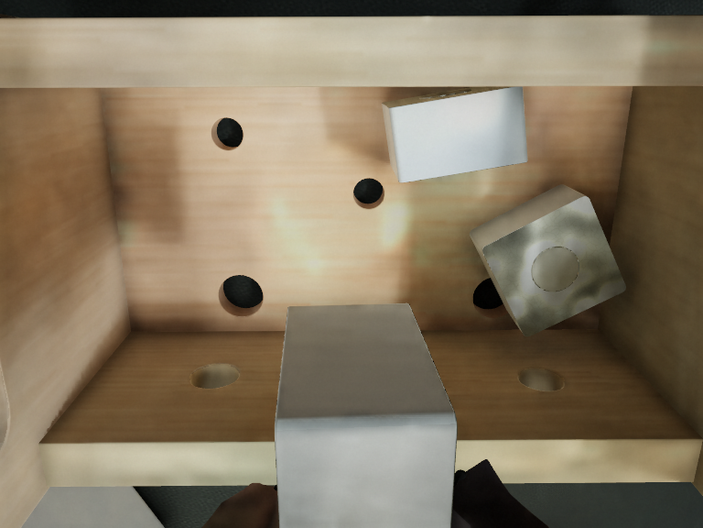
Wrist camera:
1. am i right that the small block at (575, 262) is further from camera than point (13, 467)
Yes.
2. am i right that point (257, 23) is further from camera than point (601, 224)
No.
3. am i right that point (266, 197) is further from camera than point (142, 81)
Yes.
